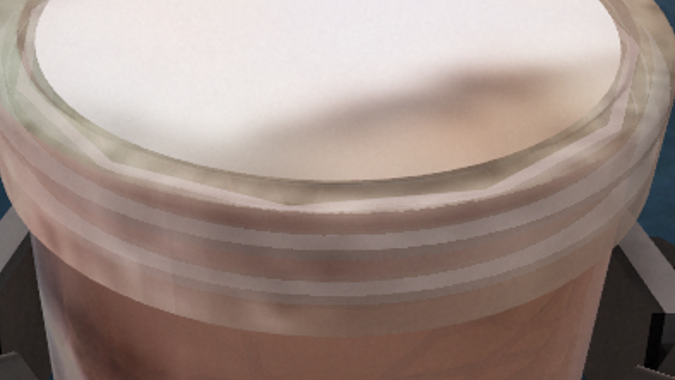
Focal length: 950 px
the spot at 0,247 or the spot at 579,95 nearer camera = the spot at 579,95
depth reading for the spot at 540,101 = 10.1 centimetres
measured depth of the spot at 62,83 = 10.2 centimetres
